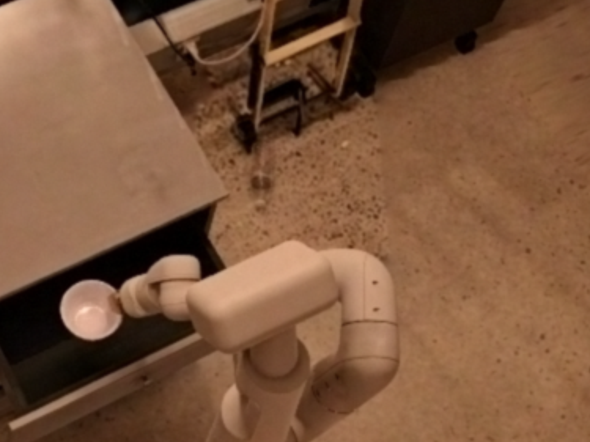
Question: how far apart the white bowl at <88, 313> and the spot at <288, 351>
Give it in centimeters. Roughly is fine. Number only.
Answer: 68

Question: From this vantage point, how far off is the white bowl at <88, 313> (centimeters)? Roughly is fine. Number only.
Answer: 285

Question: How far away from the viewer does the spot at <288, 351> sit (centimeters)? Roughly is fine. Number only.
Answer: 231

Question: Camera-to-spot at <306, 283> range (centimeters)? Roughly is fine. Number only.
Answer: 225

Question: Give an estimate of the distance between the spot at <306, 283> and the spot at <143, 370>. Give it in centimeters. Roughly is fine. Number only.
Answer: 75

Question: How far does the spot at <71, 354> sit from the spot at <101, 318> (centimeters)? Roughly is fine. Number only.
Answer: 17

Question: Which is at a greater distance from the camera, the spot at <258, 203> or the spot at <65, 298>?
Answer: spot at <258, 203>

